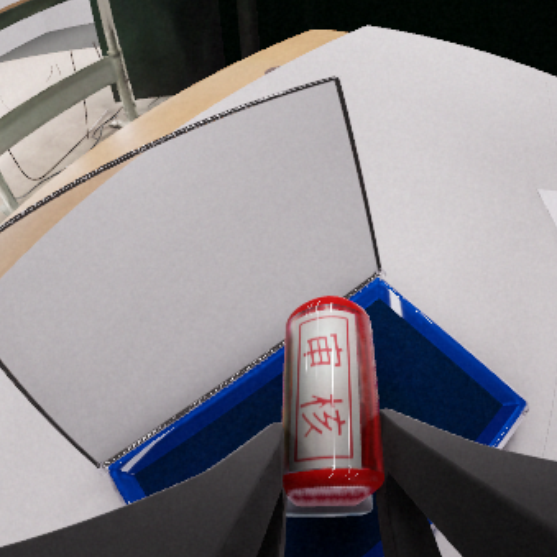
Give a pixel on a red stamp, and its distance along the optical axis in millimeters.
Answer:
(316,362), 68 millimeters

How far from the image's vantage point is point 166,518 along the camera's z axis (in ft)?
0.09

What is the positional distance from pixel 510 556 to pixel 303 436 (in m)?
0.04

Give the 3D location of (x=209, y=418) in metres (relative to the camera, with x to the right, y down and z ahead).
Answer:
(-0.025, 0.049, 0.123)

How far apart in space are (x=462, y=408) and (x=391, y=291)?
0.06m

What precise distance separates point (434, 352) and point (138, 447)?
0.12 m

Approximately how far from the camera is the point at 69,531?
0.85 inches

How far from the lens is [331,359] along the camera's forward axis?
67mm

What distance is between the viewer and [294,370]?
0.07 metres

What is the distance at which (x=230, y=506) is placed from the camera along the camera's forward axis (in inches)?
1.21

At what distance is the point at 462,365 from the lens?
5.02 inches

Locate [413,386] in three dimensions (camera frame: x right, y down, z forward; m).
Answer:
(0.048, 0.039, 0.124)

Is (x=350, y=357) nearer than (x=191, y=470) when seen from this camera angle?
Yes

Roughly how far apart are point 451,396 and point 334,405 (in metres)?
0.08

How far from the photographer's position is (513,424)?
4.28 inches

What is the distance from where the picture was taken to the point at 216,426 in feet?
0.40

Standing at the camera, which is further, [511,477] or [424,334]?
[424,334]

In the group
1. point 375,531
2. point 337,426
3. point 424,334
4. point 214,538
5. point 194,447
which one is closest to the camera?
point 214,538
